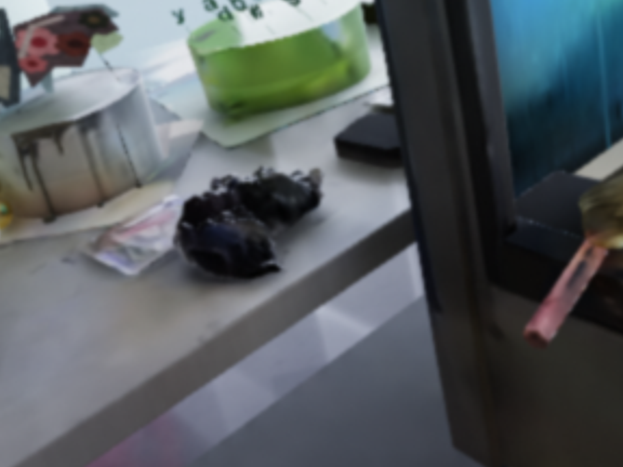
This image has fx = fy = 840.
- i need the depth for the spot at (290, 187)
- 74.5cm
- For this image, determine the depth of the black bag at pixel (258, 206).
- 72.5cm
- Checking: how far is the white cake at pixel (59, 180) from my camera right now?
- 86.3cm
